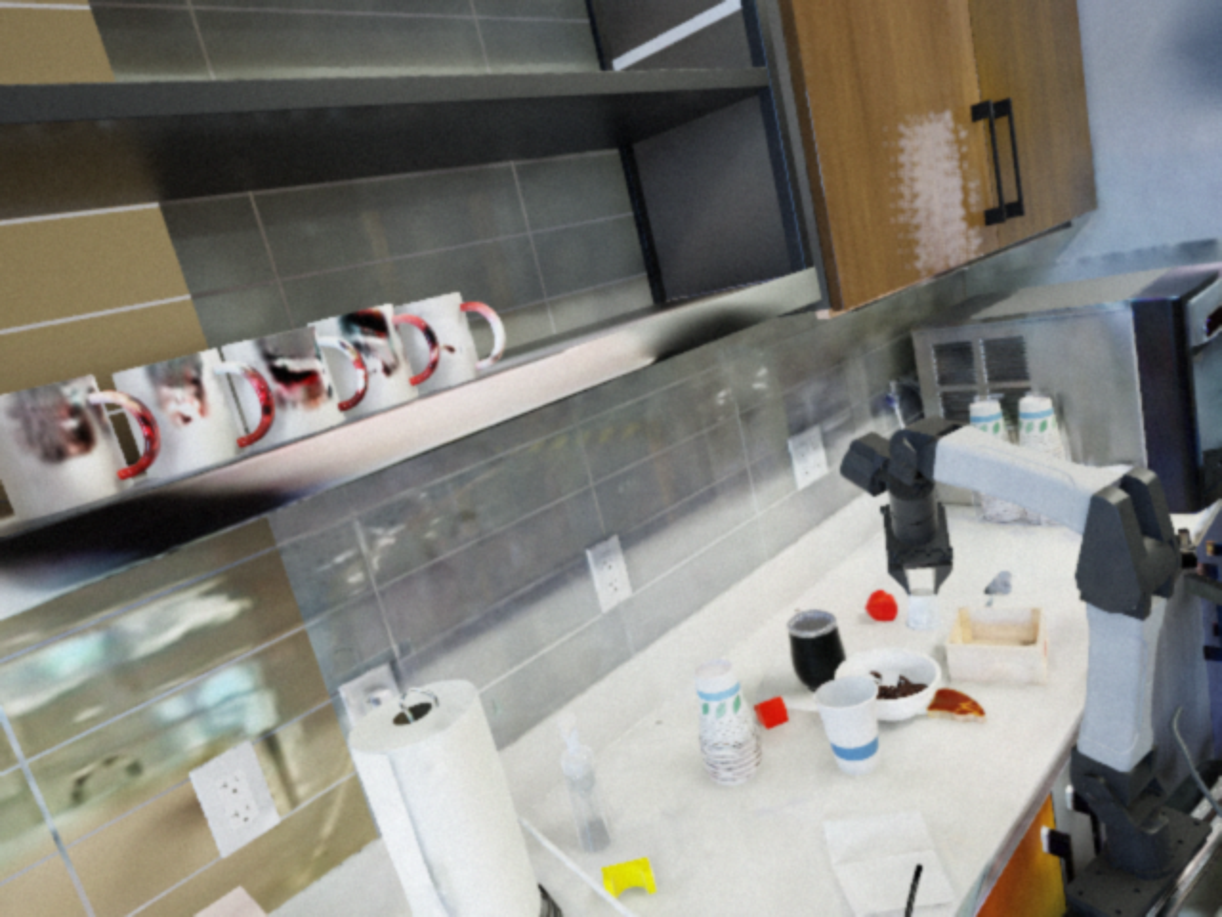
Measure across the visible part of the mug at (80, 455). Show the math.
Actual size ≈ 9.3 cm
Edges: (63, 380), (91, 502)
Size in the image = sqrt((91 - 63)^2 + (502 - 380)^2) = 125 px
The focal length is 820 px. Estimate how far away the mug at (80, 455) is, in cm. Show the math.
Distance from the camera = focal length * actual size / size in the image = 820 * 9.3 / 125 = 61.0 cm
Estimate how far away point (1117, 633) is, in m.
0.850
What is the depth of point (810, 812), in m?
1.094
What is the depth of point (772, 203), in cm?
124.3
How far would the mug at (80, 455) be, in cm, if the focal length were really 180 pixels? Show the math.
Distance from the camera = focal length * actual size / size in the image = 180 * 9.3 / 125 = 13.4 cm
